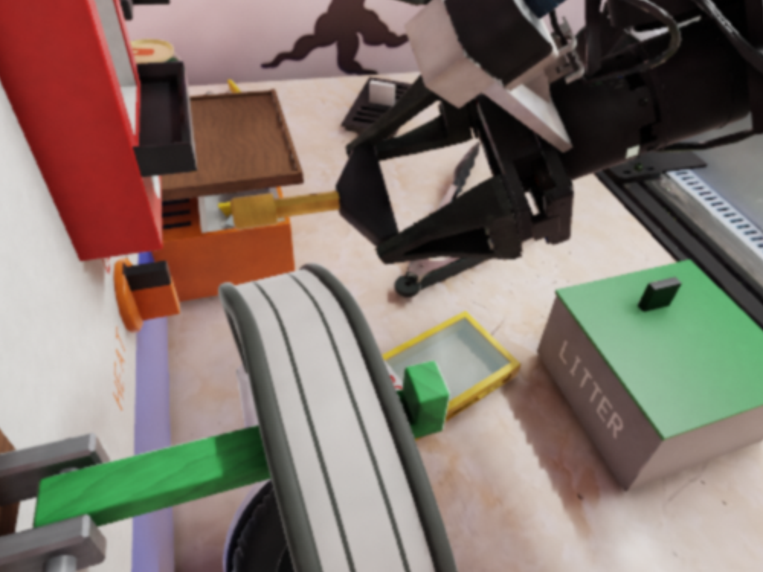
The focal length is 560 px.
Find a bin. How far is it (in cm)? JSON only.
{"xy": [672, 397], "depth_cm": 36.5}
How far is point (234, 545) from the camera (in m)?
0.264
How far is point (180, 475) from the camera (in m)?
0.130
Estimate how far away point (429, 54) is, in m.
0.218
